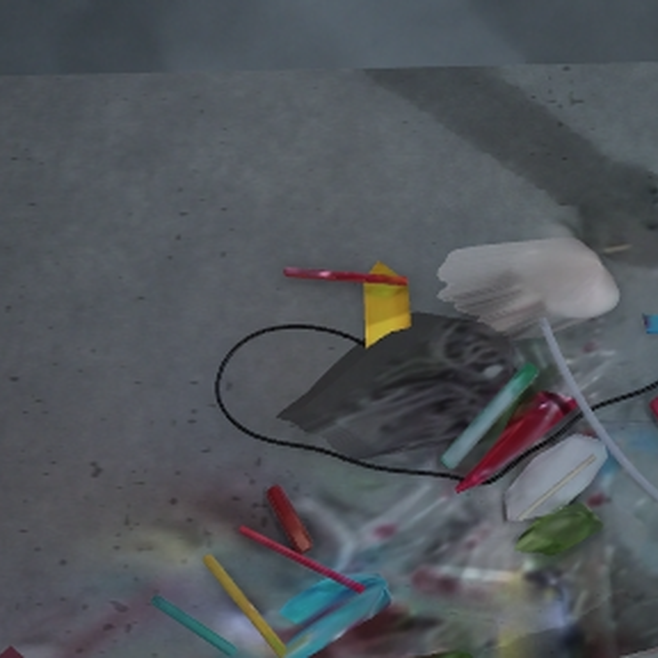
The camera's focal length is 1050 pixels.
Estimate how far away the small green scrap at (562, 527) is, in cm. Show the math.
Real span ≈ 6.7 cm
Opposite edges: (518, 550), (594, 512)
Span in the image = √((594 - 518)² + (550 - 512)²) = 85 px
Depth = focal length · real span / span in the image = 1050 · 6.7 / 85 = 82.8 cm
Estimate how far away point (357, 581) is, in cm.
84.2
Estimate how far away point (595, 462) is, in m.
0.853
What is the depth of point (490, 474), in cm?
85.6
